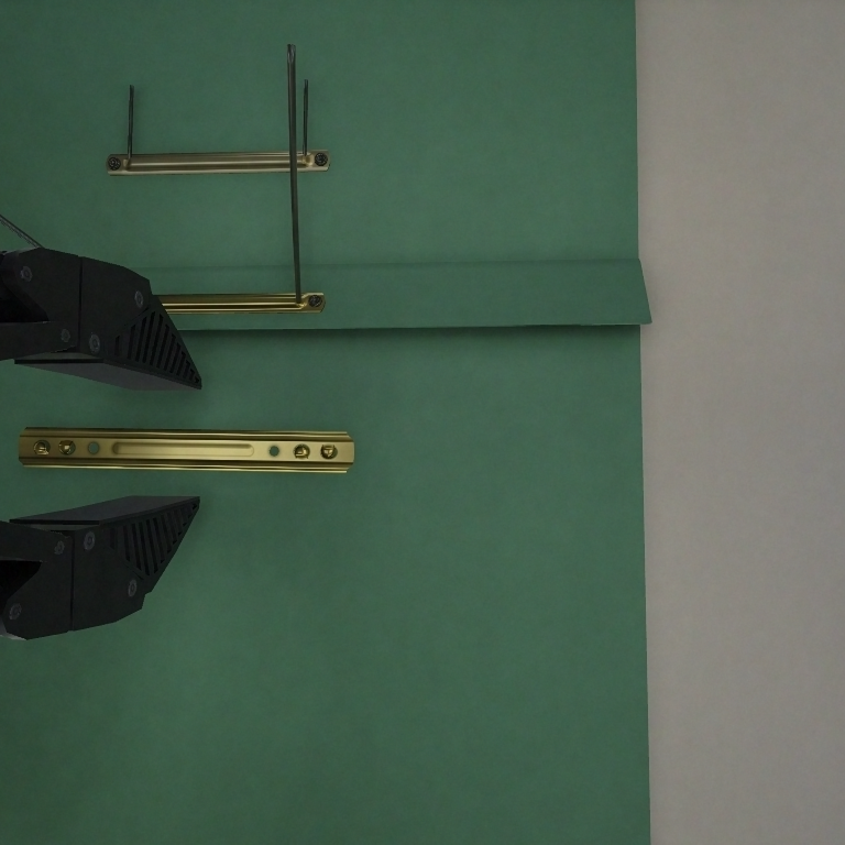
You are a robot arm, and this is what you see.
what correction lines the end effector up with point 280,88? horizontal and vertical
Options: 0.037 meters to the right; 0.155 meters up | 0.037 meters to the left; 0.155 meters down | 0.037 meters to the left; 0.155 meters up | 0.037 meters to the right; 0.155 meters down
0.037 meters to the right; 0.155 meters up
what correction lines the end effector up with point 361,774? horizontal and vertical
Options: 0.073 meters to the right; 0.135 meters up | 0.073 meters to the left; 0.135 meters up | 0.073 meters to the right; 0.135 meters down | 0.073 meters to the left; 0.135 meters down
0.073 meters to the right; 0.135 meters down
what correction lines the end effector up with point 611,120? horizontal and vertical
Options: 0.178 meters to the right; 0.135 meters up | 0.178 meters to the left; 0.135 meters up | 0.178 meters to the left; 0.135 meters down | 0.178 meters to the right; 0.135 meters down
0.178 meters to the right; 0.135 meters up
How far is the gold metal clip strip near 174,446 from where the fingertips are? I need it in metres.
0.023 meters
How much more must the gripper move forward for its fingers to be level with point 280,88? I need it in metres.
0.022 meters
Is the gripper going to be short of point 361,774 even after moving 0.05 meters in the direction it points?
Options: No | Yes
No
